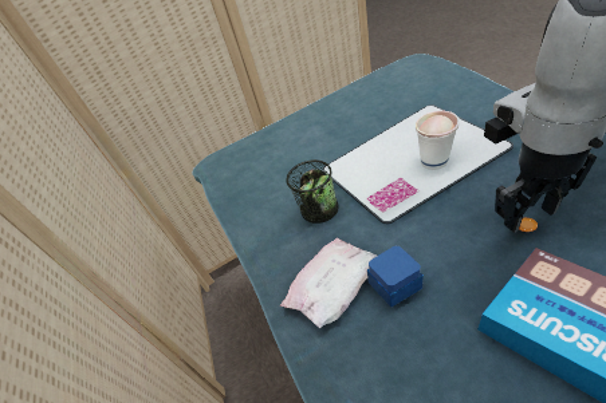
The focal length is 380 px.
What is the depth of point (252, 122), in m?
1.31
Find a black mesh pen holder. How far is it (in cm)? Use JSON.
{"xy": [309, 218], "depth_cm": 78.6}
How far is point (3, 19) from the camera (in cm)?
82.5
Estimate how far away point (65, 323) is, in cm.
62.9
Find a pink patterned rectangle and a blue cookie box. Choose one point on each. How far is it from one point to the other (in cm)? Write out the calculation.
Pink patterned rectangle: pixel (385, 204), depth: about 74.2 cm
Blue cookie box: pixel (577, 324), depth: about 47.1 cm
Offset across the image: about 24.0 cm
Depth offset = 74.2 - 47.1 = 27.1 cm
Straight-line distance = sqrt(offset across the image^2 + depth offset^2) = sqrt(24.0^2 + 27.1^2) = 36.2 cm
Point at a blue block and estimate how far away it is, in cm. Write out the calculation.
Location: (398, 284)
Edge pixels: (381, 253), (408, 297)
Apparent size = sqrt((408 - 381)^2 + (297 - 253)^2) = 52 px
Real size: about 8.2 cm
Depth = focal length * real size / apparent size = 380 * 8.2 / 52 = 59.9 cm
